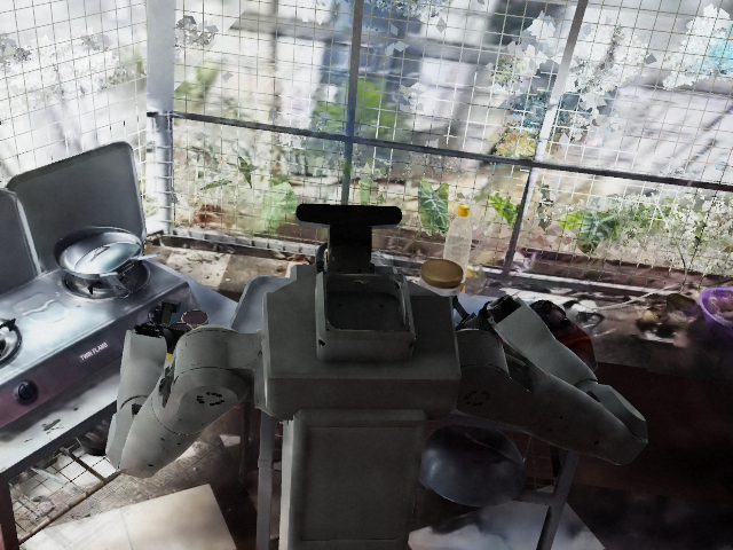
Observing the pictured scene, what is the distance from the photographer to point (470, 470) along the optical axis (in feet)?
7.623

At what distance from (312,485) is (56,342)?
1224 millimetres

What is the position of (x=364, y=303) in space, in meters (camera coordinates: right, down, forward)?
(-0.002, 0.040, 1.219)

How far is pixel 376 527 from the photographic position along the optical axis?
4.211 feet

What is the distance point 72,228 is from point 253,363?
1.421m

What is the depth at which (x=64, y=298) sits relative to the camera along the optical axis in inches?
93.26

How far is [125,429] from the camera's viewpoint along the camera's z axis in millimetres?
1678

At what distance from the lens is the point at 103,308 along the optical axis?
2341mm

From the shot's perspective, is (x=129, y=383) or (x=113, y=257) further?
(x=113, y=257)

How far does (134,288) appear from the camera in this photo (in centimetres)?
243.2

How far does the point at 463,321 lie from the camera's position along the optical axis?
2175 mm

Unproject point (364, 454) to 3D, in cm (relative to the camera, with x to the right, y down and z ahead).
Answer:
(-0.2, 25.1, 119.8)

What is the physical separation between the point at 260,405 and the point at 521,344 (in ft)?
2.403

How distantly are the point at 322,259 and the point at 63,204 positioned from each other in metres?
0.774

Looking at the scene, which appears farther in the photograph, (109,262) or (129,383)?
(109,262)

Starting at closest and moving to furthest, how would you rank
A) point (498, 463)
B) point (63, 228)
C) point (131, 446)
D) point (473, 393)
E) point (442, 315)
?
1. point (442, 315)
2. point (473, 393)
3. point (131, 446)
4. point (498, 463)
5. point (63, 228)

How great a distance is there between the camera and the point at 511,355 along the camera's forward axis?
58.50 inches
